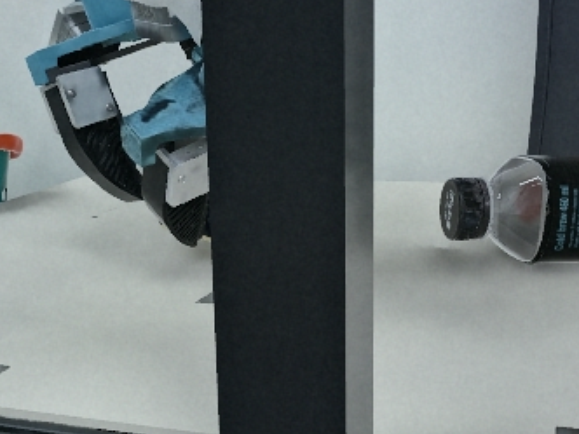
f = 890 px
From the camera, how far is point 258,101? roughly 10.2 inches
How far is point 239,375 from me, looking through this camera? roughly 11.0 inches
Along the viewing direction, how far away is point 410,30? roughly 34.6 inches
